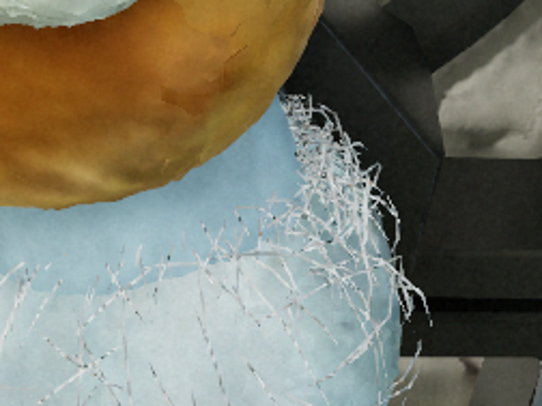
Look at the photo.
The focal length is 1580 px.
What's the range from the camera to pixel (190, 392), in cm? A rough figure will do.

Around 12 centimeters.

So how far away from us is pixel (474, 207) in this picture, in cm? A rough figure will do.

Around 18 centimeters.

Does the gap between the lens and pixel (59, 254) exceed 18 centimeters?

No.

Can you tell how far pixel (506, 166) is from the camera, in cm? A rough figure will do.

Around 19 centimeters.

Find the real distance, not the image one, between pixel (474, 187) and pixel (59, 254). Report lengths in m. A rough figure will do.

Around 0.07 meters.

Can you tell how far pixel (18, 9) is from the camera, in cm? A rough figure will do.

Around 9 centimeters.

